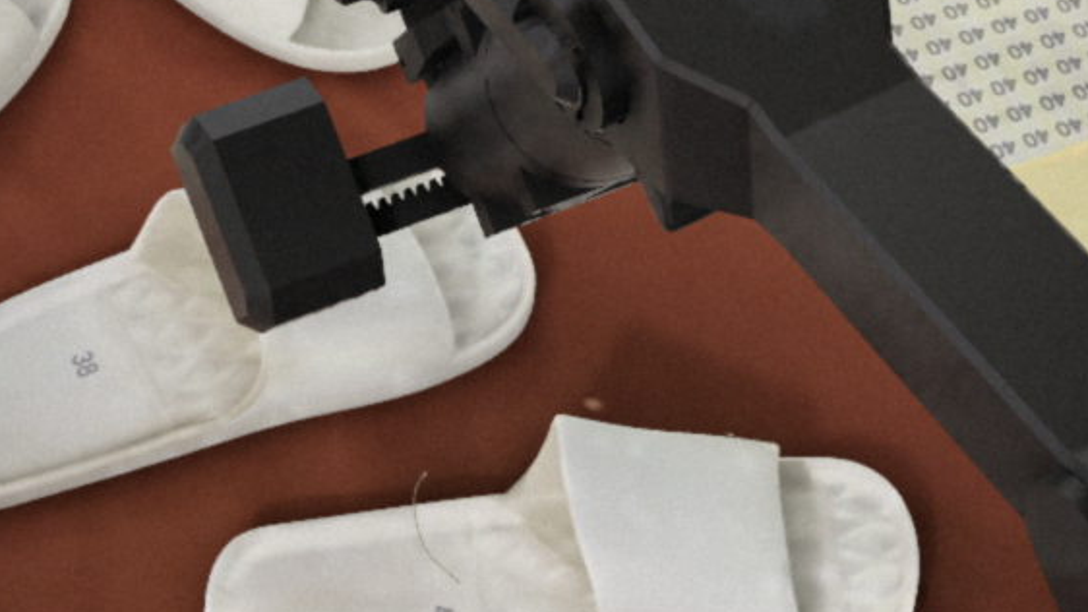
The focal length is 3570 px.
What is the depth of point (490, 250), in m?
1.303
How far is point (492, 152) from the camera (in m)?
0.946
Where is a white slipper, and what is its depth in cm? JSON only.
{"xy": [661, 525], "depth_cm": 118.7}
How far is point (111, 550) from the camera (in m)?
1.241
